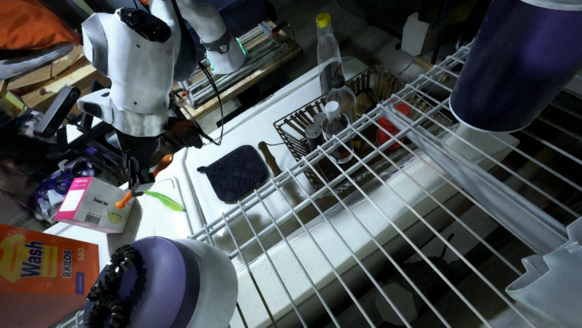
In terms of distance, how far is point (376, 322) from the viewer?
3.815 ft

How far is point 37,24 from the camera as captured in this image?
1.481m

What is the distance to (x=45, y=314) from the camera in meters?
0.577

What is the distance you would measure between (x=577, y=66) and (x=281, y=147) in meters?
0.593

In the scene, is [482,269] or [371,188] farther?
[482,269]

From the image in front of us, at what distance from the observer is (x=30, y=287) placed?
19.97 inches

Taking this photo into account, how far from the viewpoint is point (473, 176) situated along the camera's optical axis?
10.30 inches

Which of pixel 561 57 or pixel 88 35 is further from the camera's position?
pixel 88 35

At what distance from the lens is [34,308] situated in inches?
21.39

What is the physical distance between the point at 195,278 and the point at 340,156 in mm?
462

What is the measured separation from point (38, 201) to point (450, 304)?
2.504 meters

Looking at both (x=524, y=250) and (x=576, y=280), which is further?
(x=524, y=250)

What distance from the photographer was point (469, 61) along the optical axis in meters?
0.243

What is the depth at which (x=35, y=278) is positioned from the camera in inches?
20.66

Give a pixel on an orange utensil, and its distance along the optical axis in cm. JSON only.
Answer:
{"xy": [166, 164], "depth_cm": 53.0}

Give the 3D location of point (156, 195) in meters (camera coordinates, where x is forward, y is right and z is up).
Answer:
(0.716, -0.396, -0.091)

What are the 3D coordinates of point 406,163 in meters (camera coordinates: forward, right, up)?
(0.498, 0.237, 0.001)

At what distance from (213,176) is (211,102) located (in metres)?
0.466

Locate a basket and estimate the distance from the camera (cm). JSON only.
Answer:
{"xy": [261, 147], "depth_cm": 55.6}
